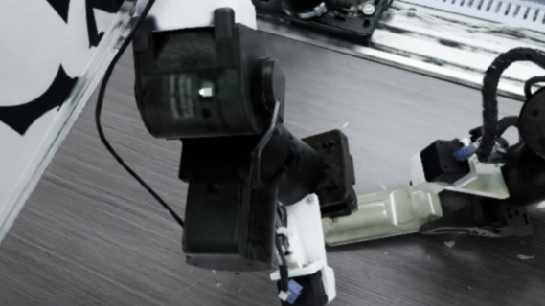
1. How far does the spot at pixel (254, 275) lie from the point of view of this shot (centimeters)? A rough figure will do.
Roughly 64 centimetres from the viewpoint.
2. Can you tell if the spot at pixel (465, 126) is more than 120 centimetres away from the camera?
No.
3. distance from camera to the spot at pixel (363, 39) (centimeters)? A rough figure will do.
I'd estimate 73 centimetres.
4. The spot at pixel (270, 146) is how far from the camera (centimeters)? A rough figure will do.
It's 41 centimetres away.
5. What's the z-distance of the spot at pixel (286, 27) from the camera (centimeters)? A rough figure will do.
Its depth is about 77 centimetres.
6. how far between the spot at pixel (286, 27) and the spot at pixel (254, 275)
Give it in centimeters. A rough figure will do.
Roughly 34 centimetres.
